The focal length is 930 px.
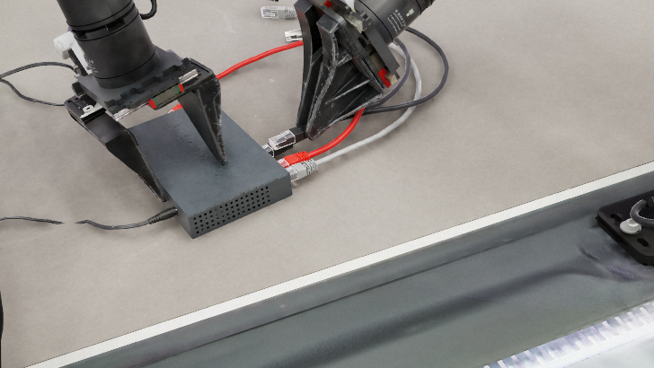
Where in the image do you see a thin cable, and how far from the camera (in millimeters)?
(13, 71), 903 millimeters

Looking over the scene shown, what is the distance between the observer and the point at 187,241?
0.798 meters

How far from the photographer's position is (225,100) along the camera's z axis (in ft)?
3.196

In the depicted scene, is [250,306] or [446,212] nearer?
[250,306]

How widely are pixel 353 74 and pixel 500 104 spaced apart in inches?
6.71

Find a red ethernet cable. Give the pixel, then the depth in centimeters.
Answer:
(235,67), 101.1 centimeters

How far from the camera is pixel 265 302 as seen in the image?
0.750m

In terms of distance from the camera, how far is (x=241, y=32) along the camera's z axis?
109.2cm

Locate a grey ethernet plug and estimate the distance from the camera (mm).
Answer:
[303, 166], 839 mm

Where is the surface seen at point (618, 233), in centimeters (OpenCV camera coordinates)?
(23.2, 4.0, 74.0)

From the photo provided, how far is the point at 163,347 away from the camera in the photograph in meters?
0.718

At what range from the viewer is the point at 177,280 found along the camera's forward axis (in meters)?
0.760

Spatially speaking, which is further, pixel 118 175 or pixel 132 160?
pixel 118 175

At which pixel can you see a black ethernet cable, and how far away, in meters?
(392, 109), 0.904 meters

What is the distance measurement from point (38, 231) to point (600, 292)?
479 mm

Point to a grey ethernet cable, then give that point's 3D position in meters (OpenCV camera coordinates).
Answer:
(380, 135), at (0.051, -0.046, 0.884)

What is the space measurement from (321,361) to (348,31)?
28.5 centimetres

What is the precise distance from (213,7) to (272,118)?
0.892ft

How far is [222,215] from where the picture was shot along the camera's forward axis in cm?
80.7

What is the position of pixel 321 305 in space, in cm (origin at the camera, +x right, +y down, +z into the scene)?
(-0.5, 9.4, 72.2)

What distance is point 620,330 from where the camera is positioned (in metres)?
0.684

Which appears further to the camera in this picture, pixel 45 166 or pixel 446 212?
pixel 45 166

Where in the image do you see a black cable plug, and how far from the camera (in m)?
(294,137), 0.857 m
